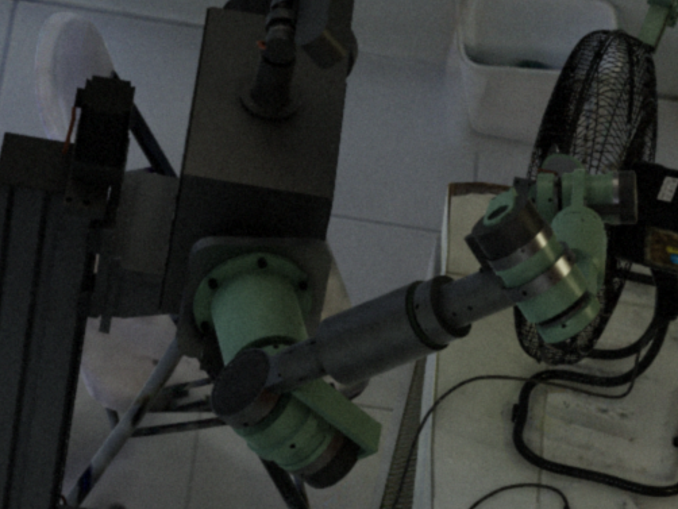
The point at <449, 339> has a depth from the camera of 3.65m.
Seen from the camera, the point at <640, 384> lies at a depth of 4.63m.
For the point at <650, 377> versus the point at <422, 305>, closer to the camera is the point at <422, 305>.
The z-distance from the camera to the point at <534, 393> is 4.59m.
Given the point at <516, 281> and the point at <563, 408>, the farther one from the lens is the point at <563, 408>.
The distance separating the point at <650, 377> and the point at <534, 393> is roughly 0.16m.
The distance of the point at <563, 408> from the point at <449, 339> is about 0.96m.
